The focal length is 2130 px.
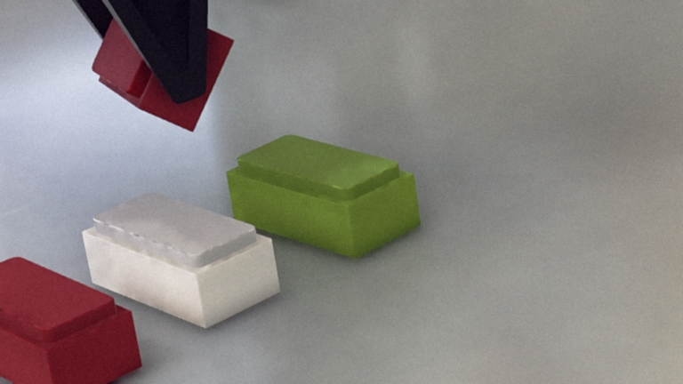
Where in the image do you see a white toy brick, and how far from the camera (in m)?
(130,244), 0.700 m

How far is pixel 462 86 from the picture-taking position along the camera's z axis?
858mm

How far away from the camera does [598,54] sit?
0.870 meters

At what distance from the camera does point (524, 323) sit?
65.3 centimetres

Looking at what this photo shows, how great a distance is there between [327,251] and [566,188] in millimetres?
89

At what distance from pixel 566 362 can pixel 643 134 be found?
17.8cm

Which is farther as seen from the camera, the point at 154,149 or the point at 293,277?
the point at 154,149

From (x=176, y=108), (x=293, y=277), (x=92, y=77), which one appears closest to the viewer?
(x=176, y=108)

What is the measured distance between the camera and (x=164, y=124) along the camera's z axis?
86.6cm

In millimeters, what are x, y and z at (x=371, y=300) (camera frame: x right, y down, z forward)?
(10, 35, 684)

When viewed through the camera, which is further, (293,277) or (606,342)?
(293,277)

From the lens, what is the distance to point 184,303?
683 millimetres

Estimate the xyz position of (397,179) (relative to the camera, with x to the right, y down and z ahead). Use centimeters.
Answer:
(1.9, -0.4, 72.2)

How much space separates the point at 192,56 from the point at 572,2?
32.3cm

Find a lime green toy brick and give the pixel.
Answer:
(334,203)

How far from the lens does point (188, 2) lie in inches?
25.42

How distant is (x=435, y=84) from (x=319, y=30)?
10.3 cm

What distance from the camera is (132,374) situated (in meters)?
0.658

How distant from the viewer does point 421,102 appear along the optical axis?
0.847 m
